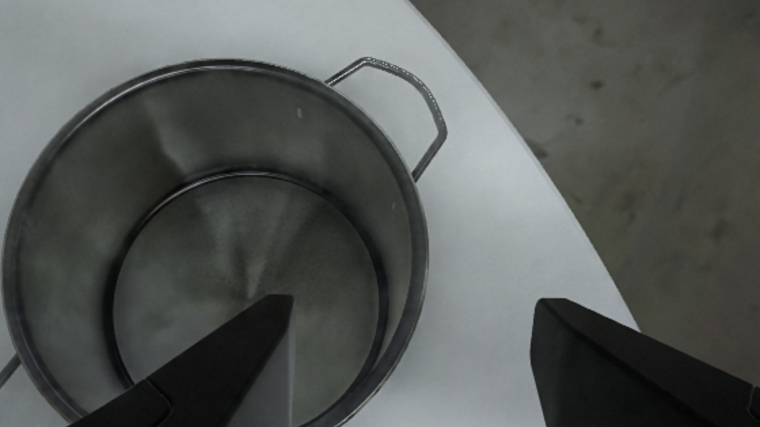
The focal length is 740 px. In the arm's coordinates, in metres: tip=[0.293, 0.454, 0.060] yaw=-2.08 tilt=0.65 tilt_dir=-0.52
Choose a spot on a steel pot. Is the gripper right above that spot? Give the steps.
Steel pot: pixel (139, 241)
Spot straight below the gripper: (384, 368)
Gap right in the picture ≈ -0.073 m
Gap up in the picture ≈ 0.045 m
Picture right, in the arm's axes = (cos(yaw), sin(yaw)) = (cos(-2.08), sin(-2.08)) = (-0.487, -0.873)
Picture up, in the arm's axes = (-sin(yaw), cos(yaw)) = (0.873, -0.487)
Move = gap right × picture right + gap up × picture up = -0.073 × (-0.487, -0.873) + 0.045 × (0.873, -0.487) = (0.075, 0.042) m
New position = tip + move = (0.293, 0.454) + (0.075, 0.042) = (0.368, 0.496) m
Length of the move = √(0.075² + 0.042²) = 0.086 m
Lined up (within 0.02 m)? 0.086 ≥ 0.02, so no
